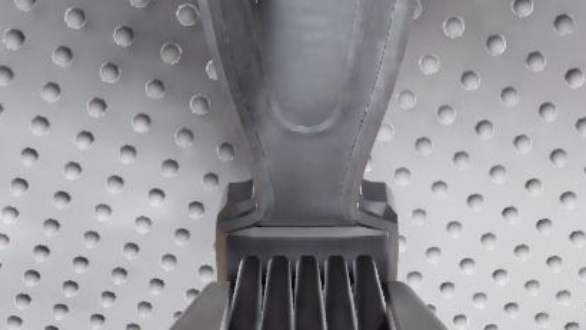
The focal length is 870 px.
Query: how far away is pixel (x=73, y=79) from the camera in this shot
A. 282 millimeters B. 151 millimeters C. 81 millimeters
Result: B.
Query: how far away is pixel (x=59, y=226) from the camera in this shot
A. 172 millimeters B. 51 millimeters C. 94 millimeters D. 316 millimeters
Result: A.
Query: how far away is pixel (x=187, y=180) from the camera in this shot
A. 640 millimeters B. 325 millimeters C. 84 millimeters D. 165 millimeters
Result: D.
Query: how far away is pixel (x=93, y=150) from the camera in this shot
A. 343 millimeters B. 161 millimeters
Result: B.
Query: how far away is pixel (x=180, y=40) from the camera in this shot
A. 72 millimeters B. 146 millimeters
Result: B.
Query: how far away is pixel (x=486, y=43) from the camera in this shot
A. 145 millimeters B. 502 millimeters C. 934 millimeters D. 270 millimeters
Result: A.
